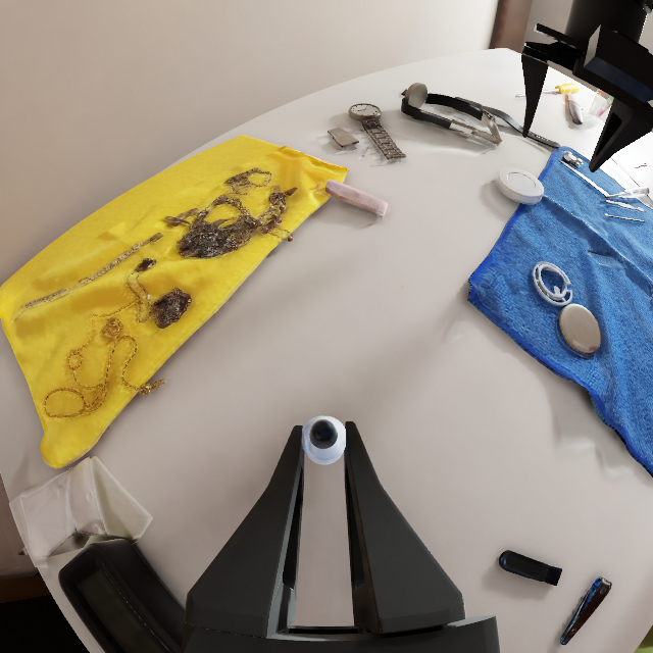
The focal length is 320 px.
What's the depth of the point at column 6, row 316 in this frame?

Roughly 8.3 inches.

Say how far the round lid at column 513, row 186 is from the point at column 146, row 214.

Roughly 13.3 inches.

Which has more distance from the camera: the steel wristwatch at column 373, row 124 or the clear plastic bag at column 82, row 495?

The steel wristwatch.

